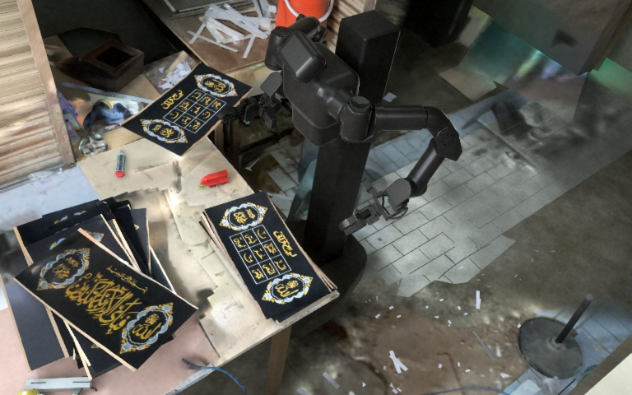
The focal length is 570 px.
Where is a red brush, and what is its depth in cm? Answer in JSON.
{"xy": [208, 183], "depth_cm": 233.8}
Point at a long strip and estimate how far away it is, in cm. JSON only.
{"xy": [139, 99], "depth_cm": 271.1}
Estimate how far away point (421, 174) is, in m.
2.006
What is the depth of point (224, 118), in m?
2.266
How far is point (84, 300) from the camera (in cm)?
176.9
